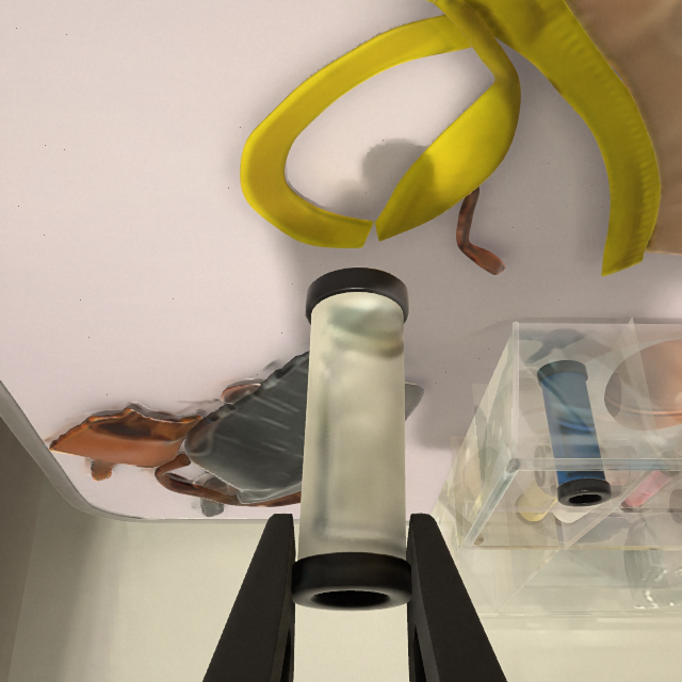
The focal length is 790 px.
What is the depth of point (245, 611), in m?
0.098
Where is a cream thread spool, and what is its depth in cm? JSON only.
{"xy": [342, 512], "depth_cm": 11.6}
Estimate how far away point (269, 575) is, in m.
0.104
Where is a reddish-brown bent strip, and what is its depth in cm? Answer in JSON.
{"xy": [496, 268], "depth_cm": 23.9}
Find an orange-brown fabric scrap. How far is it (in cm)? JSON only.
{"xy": [151, 443], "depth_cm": 35.1}
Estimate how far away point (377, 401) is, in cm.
12.5
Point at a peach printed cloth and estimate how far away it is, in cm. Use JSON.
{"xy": [651, 204], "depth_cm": 20.7}
